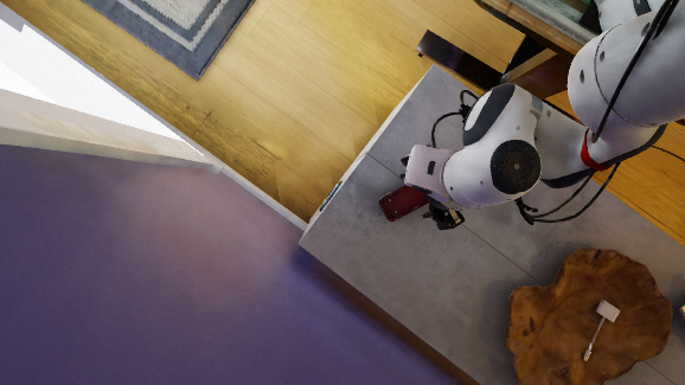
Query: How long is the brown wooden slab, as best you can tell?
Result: About 30.1 cm
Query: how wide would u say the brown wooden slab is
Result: About 21.2 cm
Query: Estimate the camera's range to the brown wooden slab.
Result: About 111.7 cm
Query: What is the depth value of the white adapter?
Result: About 110.7 cm
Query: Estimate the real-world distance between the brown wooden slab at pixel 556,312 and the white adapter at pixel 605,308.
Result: About 8.8 cm
